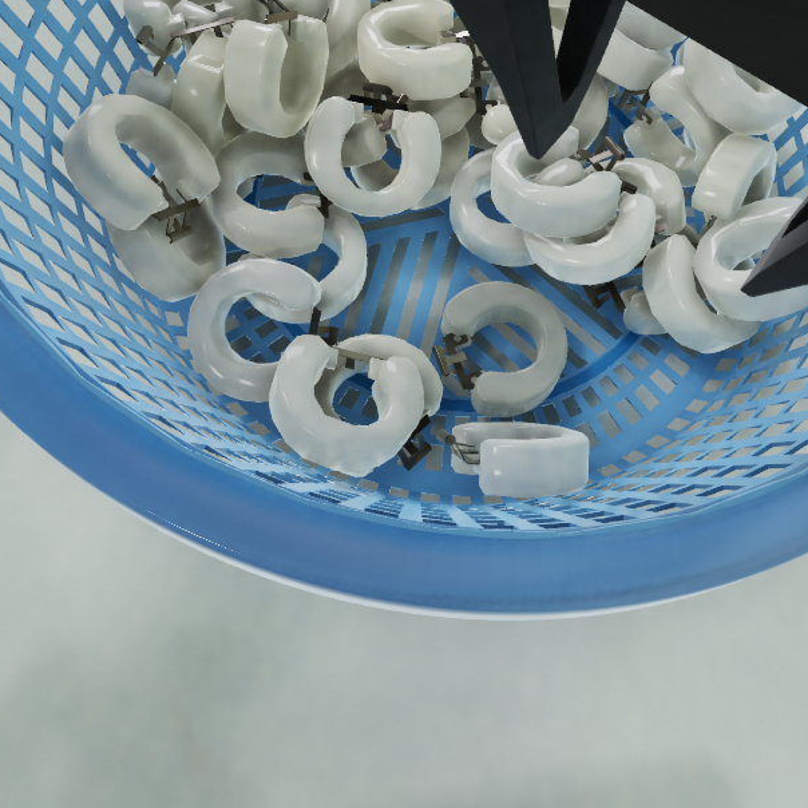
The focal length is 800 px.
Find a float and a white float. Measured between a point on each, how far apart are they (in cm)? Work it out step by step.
Float: at (392, 20), depth ≈ 26.4 cm
White float: at (503, 301), depth ≈ 24.9 cm
Gap across the image ≈ 9.9 cm
Depth gap = 26.4 - 24.9 = 1.5 cm
Total distance = √(gap across the image² + depth gap²) = √(9.9² + 1.5²) = 10.0 cm
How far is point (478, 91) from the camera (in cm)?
26.6
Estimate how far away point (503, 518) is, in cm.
17.3
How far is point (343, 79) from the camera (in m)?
0.272
